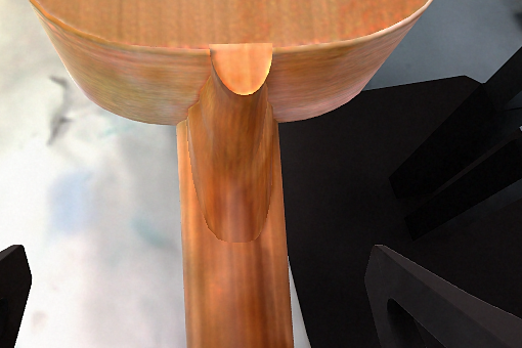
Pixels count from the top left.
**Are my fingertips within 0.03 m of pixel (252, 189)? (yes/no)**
No.

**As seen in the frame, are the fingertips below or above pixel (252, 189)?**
Below.

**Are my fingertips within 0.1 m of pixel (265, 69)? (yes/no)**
Yes.

